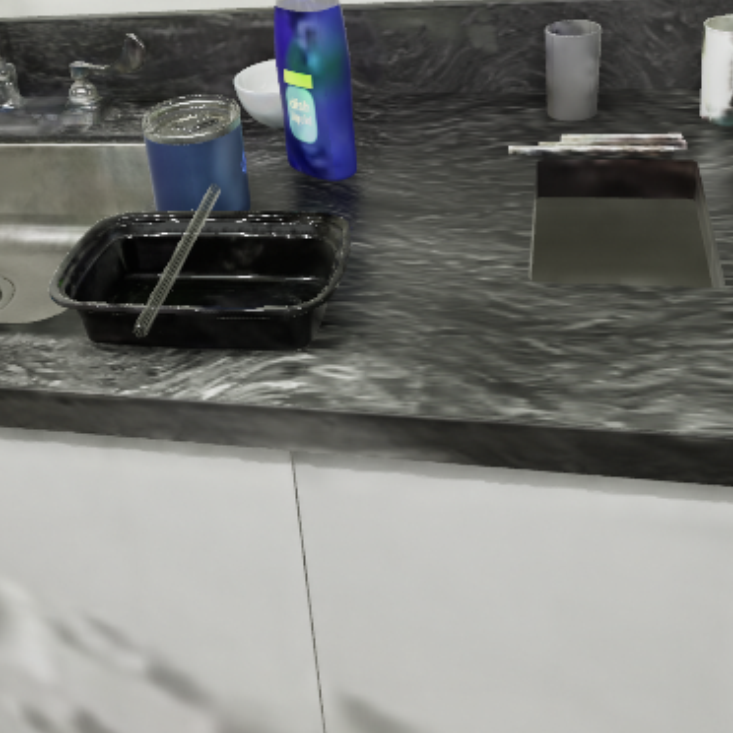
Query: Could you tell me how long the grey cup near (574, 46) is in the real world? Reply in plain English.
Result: The span of the grey cup near (574, 46) along its longest direction is 0.106 metres.
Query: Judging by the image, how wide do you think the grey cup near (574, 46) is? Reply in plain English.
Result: The physical width of the grey cup near (574, 46) comes out to 0.051 metres.
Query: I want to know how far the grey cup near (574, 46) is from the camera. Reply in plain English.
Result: From where the picture was taken, the grey cup near (574, 46) is about 1.105 metres away.
